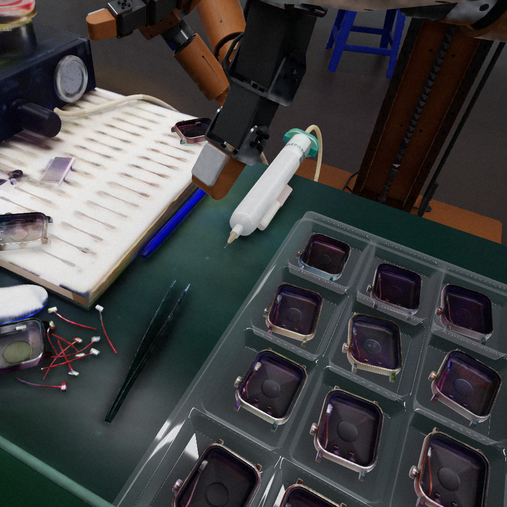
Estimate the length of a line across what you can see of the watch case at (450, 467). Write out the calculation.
Actual size ≈ 4.7 cm
Endpoints: (411, 467), (490, 467)
Apparent size = 490 - 411 = 79 px
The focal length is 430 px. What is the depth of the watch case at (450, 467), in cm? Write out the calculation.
Depth = focal length * actual size / apparent size = 430 * 4.7 / 79 = 25.6 cm
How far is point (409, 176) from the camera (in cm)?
96.8
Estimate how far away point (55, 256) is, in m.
0.341
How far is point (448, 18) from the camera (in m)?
0.187
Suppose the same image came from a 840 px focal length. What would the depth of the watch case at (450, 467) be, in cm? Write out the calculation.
Depth = focal length * actual size / apparent size = 840 * 4.7 / 79 = 50.0 cm
